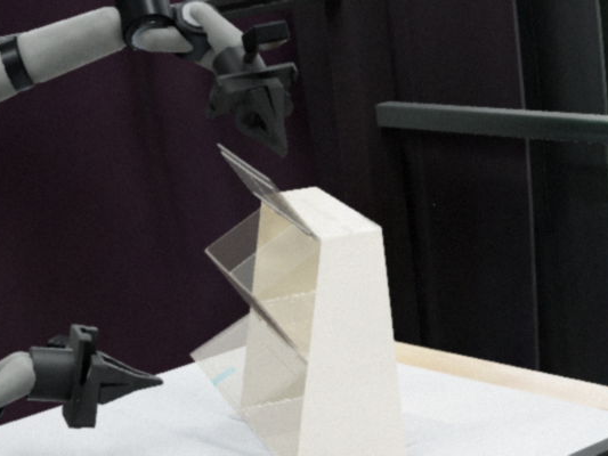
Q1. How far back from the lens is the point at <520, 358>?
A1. Approx. 3.42 meters

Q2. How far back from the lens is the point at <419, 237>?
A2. Approx. 3.55 meters

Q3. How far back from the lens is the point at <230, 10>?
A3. Approx. 3.25 meters

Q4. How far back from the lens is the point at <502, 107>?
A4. Approx. 3.30 meters

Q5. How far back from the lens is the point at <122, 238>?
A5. Approx. 3.44 meters

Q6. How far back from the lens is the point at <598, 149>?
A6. Approx. 3.34 meters

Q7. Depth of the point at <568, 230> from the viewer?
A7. Approx. 3.44 meters

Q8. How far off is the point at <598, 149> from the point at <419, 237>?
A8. Approx. 0.39 meters

